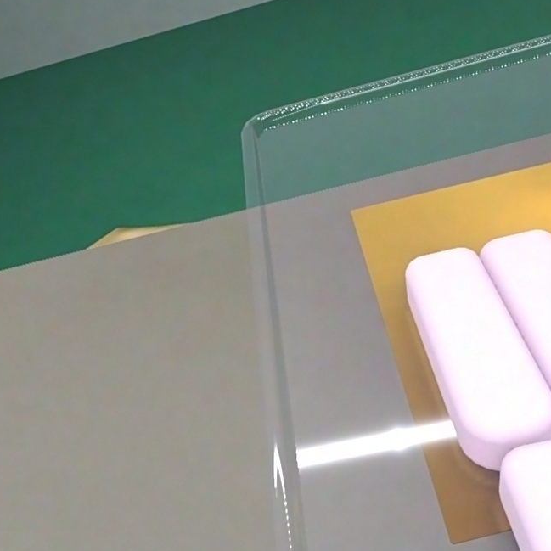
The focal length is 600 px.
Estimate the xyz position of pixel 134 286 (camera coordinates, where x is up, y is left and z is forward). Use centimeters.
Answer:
(-0.8, 7.7, 33.2)

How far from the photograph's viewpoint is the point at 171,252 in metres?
0.350

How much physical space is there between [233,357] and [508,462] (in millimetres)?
135

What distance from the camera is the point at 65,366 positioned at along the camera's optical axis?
0.291 m

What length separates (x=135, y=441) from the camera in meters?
0.243

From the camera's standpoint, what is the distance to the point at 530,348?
203 mm

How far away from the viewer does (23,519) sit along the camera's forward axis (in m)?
0.223

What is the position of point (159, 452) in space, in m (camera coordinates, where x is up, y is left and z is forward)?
(-0.072, 0.047, 0.235)

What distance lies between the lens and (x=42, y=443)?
254mm

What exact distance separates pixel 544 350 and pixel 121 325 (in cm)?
20.0

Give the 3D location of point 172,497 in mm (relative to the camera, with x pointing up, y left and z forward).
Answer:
(-84, 39, 216)

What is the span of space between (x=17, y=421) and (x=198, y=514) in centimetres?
11.0

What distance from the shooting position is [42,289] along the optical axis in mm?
352

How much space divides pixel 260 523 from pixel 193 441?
4.9cm

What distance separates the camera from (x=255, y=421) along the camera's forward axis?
0.775 feet

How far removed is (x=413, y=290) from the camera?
239 millimetres

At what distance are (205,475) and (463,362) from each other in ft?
0.339
